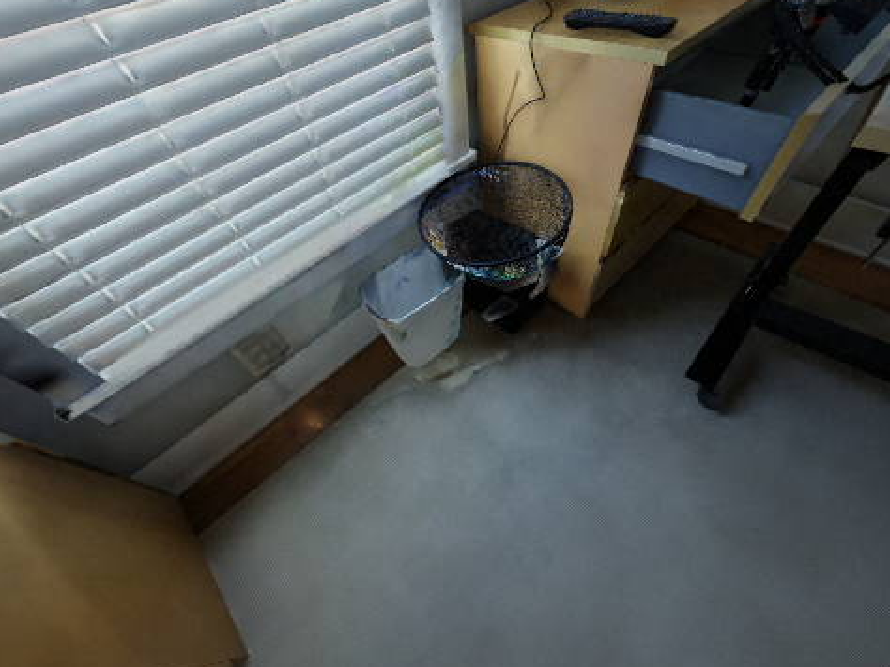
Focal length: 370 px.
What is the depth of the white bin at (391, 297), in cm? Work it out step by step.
Real span: about 32.3 cm
Opposite edges: (393, 261), (452, 343)
Apparent span = sqrt((452 - 393)^2 + (343 - 261)^2) = 101 px
Depth = focal length * real span / apparent span = 370 * 32.3 / 101 = 118.3 cm
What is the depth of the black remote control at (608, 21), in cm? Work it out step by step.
Real span: about 21.1 cm
Opposite edges: (564, 16), (673, 29)
Apparent span = sqrt((673 - 564)^2 + (29 - 16)^2) = 110 px
Depth = focal length * real span / apparent span = 370 * 21.1 / 110 = 71.0 cm
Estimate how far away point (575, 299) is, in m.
1.207
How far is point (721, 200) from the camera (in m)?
0.746
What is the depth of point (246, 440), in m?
1.107
